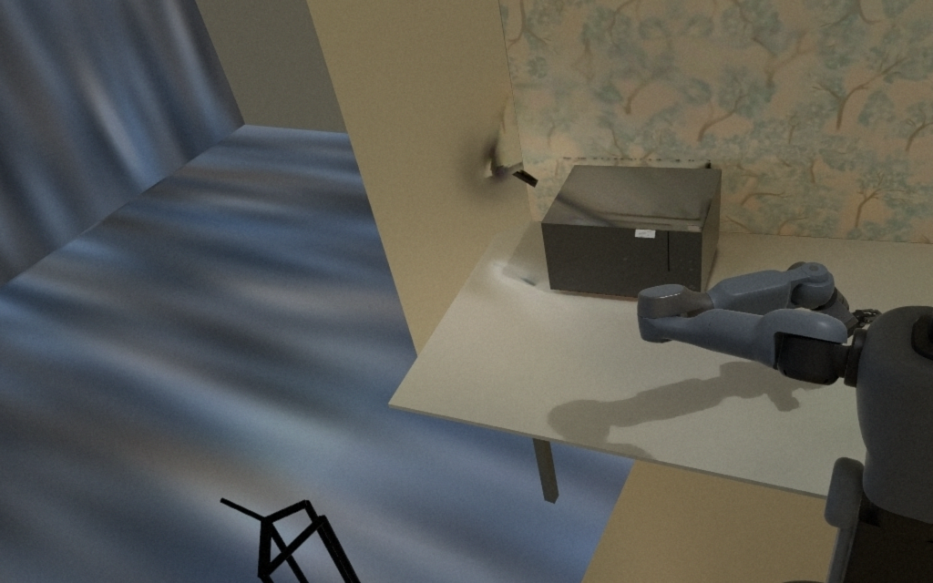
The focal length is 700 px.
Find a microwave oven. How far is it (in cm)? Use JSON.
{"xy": [597, 213], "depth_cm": 214.6}
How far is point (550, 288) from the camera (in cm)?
231.9
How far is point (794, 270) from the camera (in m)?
1.564
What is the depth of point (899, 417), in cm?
112.9
